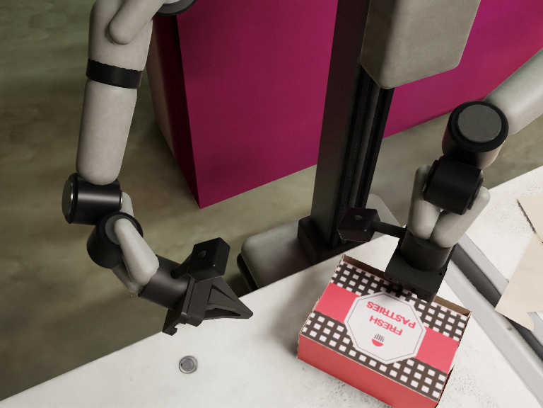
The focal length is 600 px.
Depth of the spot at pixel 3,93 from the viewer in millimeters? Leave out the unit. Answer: 2368
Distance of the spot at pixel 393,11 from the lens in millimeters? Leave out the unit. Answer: 907
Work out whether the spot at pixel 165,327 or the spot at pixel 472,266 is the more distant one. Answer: spot at pixel 472,266
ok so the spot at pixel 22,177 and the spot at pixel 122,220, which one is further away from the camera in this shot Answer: spot at pixel 22,177
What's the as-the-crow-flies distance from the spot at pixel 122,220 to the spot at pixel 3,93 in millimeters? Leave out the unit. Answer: 1935
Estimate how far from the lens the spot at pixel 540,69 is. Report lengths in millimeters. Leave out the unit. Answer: 661
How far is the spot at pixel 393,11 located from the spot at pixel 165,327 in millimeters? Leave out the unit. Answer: 571
